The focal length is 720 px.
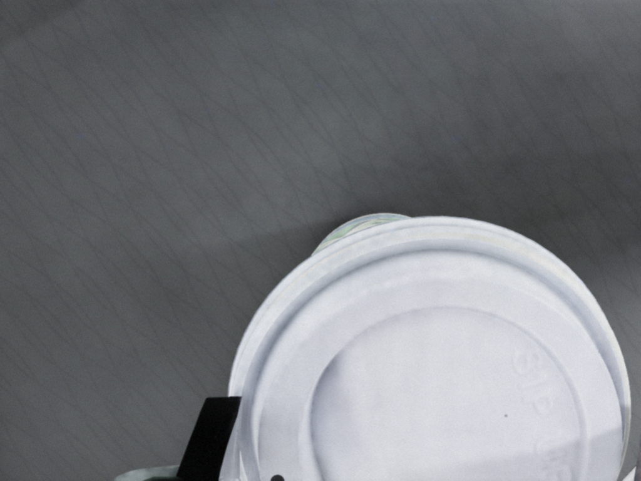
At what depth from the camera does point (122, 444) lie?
0.928 ft

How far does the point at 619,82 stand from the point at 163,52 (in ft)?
0.535

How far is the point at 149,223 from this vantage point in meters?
0.266

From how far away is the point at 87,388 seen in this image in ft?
0.912

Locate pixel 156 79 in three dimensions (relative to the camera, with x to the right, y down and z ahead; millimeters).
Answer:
(-58, -57, 256)

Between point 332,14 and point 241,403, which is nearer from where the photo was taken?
point 241,403

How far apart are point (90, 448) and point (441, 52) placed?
20.1 centimetres

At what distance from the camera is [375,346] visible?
14.7 centimetres

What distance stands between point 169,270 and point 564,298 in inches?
6.20

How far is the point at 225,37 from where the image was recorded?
9.98 inches

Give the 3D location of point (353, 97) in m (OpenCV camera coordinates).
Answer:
(0.012, -0.051, 0.258)

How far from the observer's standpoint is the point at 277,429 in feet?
0.488

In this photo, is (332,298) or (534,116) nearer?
(332,298)

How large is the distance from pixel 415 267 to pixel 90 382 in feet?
0.578

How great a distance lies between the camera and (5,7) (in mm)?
250

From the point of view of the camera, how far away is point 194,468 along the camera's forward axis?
12.0 cm

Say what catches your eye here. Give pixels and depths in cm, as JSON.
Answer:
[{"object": "coffee cup", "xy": [509, 246], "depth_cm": 15.3}]

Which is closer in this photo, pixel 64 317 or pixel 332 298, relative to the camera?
pixel 332 298
